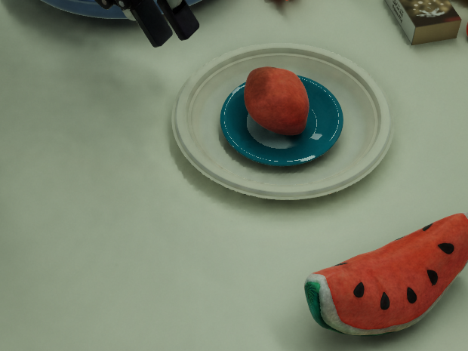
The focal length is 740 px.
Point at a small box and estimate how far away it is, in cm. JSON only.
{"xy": [422, 5], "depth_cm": 68.2}
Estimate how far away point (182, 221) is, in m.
0.55
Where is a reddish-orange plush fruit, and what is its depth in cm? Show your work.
Pixel: (266, 97)
Endpoints: (243, 94), (308, 106)
Size in the image = √((308 - 243)² + (106 - 94)²) = 66 px
Actual size ≈ 5.1 cm
Depth = focal length · actual size / size in the image = 740 · 5.1 / 66 = 57.2 cm
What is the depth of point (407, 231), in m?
0.55
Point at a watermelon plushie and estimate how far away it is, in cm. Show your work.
Pixel: (419, 260)
Endpoints: (385, 245), (417, 322)
Size in the image = √((417 - 385)² + (322 - 245)²) = 83 px
Actual size ≈ 5.4 cm
Depth = focal length · actual size / size in the image = 740 · 5.4 / 83 = 48.1 cm
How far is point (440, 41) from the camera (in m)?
0.68
